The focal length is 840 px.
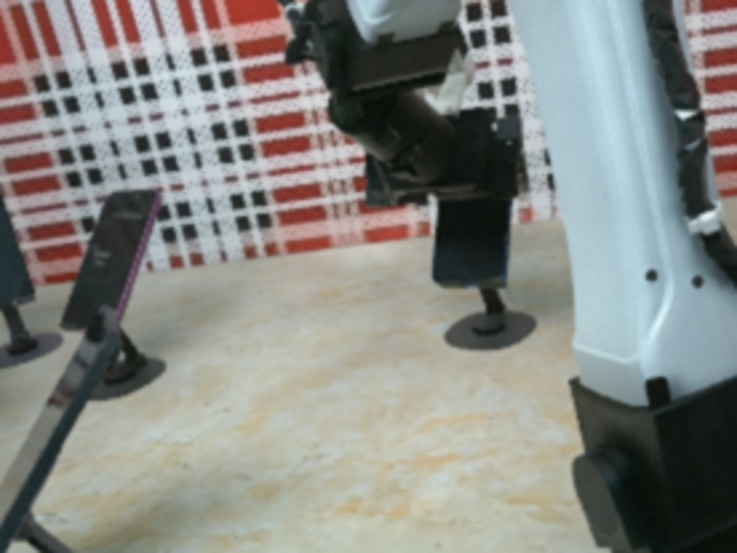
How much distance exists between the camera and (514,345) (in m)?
0.743

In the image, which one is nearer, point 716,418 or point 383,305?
point 716,418

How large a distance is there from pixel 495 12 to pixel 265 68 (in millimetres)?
310

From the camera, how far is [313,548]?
53.9cm

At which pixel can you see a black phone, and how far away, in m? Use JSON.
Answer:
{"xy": [460, 244], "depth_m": 0.755}

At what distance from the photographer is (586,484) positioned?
12.84 inches

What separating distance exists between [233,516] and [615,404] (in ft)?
1.150

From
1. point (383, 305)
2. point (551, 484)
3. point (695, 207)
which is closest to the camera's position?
point (695, 207)

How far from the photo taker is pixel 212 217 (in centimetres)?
120.8

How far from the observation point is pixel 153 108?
1153 mm

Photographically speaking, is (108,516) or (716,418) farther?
(108,516)

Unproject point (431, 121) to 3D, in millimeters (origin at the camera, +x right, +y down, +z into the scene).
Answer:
(47, -115, 616)

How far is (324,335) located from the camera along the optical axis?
2.790 feet

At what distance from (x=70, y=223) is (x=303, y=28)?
2.684ft

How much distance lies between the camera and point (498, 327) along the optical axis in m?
0.766

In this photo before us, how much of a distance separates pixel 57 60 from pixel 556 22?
0.993m

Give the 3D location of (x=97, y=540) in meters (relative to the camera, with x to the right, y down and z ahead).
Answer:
(-0.184, 0.180, 0.598)

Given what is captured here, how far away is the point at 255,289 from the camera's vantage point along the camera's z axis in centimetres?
102.2
